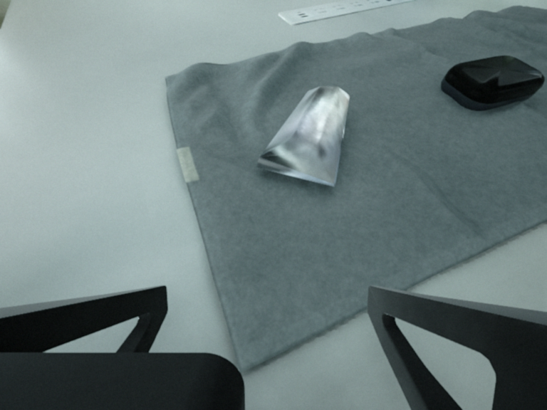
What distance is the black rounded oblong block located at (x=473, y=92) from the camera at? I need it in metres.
0.237 meters.

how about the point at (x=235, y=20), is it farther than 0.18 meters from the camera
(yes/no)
Yes.

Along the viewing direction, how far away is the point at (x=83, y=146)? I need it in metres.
0.229 meters.

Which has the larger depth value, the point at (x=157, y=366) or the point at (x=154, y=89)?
The point at (x=154, y=89).

